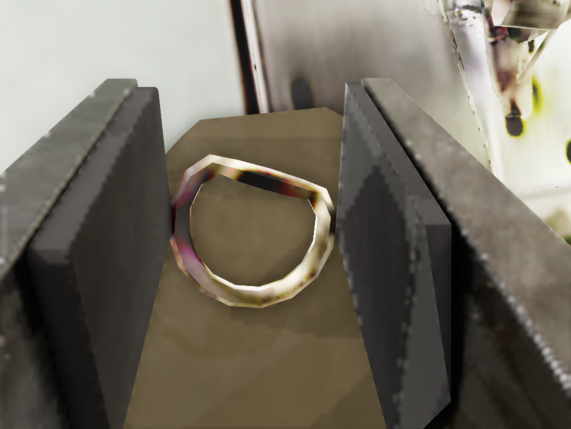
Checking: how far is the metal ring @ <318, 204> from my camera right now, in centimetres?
8.2
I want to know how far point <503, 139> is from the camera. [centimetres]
13.1
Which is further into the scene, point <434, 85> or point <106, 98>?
point <434, 85>
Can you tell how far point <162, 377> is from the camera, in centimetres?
11.9
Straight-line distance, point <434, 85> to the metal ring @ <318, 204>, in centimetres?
6.6
